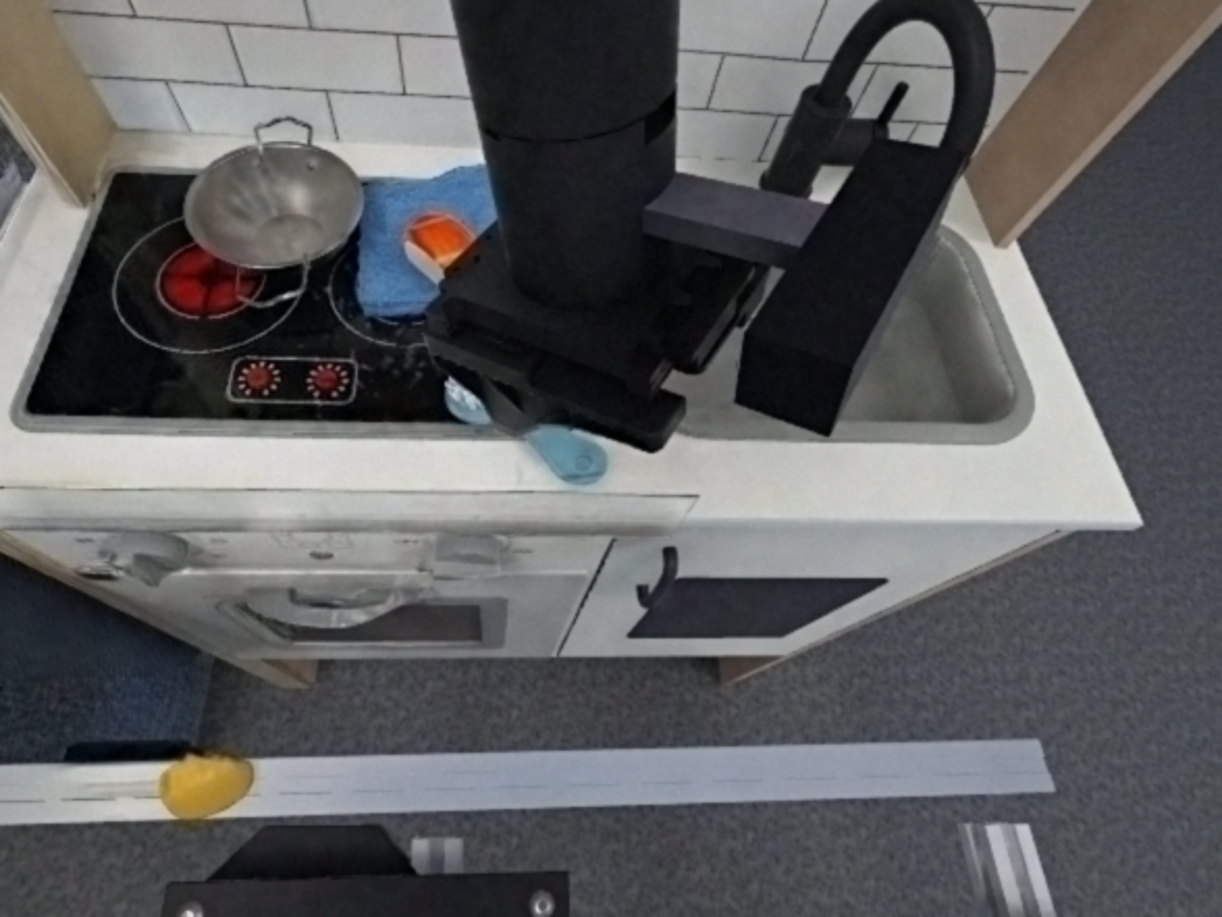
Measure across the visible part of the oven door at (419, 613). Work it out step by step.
True size ≈ 33.0 cm
Edge pixels: (155, 612), (569, 615)
Size in the image = √((569 - 155)² + (615 - 612)²) = 414 px
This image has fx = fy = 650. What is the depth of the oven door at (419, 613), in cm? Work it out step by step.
Depth = focal length × true size / size in the image = 650 × 33.0 / 414 = 51.8 cm
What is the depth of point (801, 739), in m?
0.947
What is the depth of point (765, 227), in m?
0.173
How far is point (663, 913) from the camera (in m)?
0.841
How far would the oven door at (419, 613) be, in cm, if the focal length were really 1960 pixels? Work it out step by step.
Depth = focal length × true size / size in the image = 1960 × 33.0 / 414 = 156.2 cm
